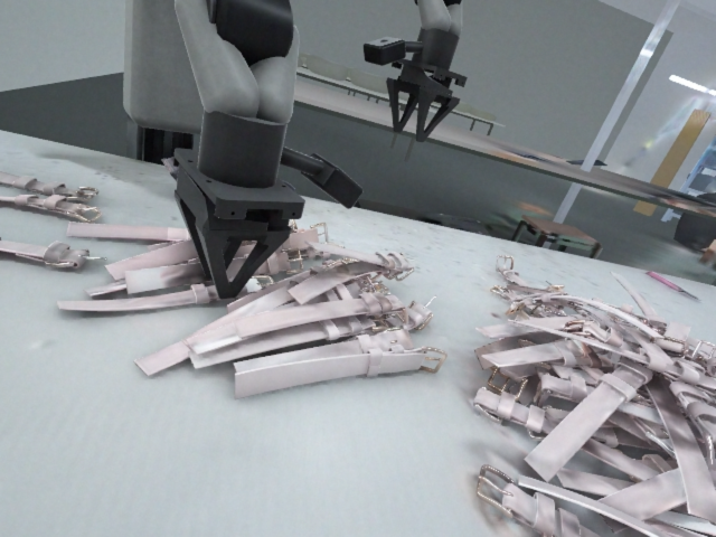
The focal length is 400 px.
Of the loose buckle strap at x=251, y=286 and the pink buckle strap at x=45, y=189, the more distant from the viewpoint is the pink buckle strap.
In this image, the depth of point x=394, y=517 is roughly 21.8 cm.
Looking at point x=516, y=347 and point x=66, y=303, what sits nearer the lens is point x=66, y=303.
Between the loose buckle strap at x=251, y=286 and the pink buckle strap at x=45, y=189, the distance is 25.6 cm.
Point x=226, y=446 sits 22.8 cm from the camera.
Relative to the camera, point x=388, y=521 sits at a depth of 21.5 cm.
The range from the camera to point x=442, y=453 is 26.6 cm.
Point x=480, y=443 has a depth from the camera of 28.4 cm.
